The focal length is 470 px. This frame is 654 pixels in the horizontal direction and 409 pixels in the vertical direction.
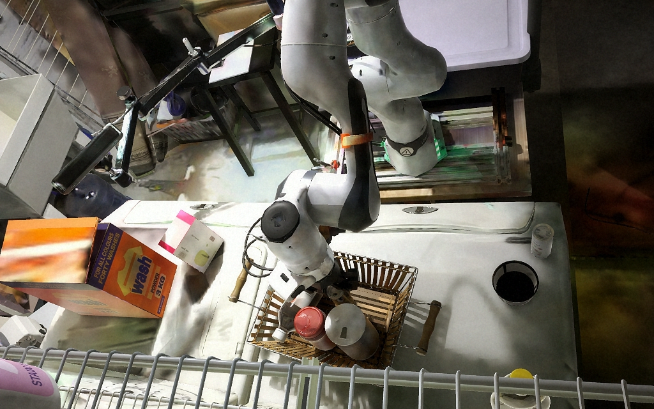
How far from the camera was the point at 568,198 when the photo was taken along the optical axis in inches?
79.36

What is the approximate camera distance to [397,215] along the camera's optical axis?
4.091 feet

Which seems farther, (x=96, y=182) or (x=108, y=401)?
(x=96, y=182)

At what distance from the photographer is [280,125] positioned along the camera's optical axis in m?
2.777

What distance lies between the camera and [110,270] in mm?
1105

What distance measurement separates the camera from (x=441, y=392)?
0.964 m

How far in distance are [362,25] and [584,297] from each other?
1439 mm

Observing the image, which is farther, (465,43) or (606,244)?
(606,244)

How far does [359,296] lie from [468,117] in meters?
0.643

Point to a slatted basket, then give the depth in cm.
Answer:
[384, 333], 105.3 cm

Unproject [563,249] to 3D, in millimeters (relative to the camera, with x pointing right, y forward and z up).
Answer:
(510, 1024, -97)

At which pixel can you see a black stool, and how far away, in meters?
(266, 55), 2.046 meters

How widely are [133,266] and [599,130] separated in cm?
200.2

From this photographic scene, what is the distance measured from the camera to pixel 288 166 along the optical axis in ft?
8.532

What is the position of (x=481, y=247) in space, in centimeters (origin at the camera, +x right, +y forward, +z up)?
(35.2, 108.4, -9.8)

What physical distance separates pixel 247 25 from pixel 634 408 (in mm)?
2240

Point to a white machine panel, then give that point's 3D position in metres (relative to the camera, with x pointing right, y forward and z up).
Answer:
(510, 215), at (0.443, 1.147, -0.025)

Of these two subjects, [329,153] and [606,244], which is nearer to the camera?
[329,153]

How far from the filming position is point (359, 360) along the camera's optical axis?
1.040m

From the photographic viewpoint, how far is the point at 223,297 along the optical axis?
4.014 ft

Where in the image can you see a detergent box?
[64, 264]
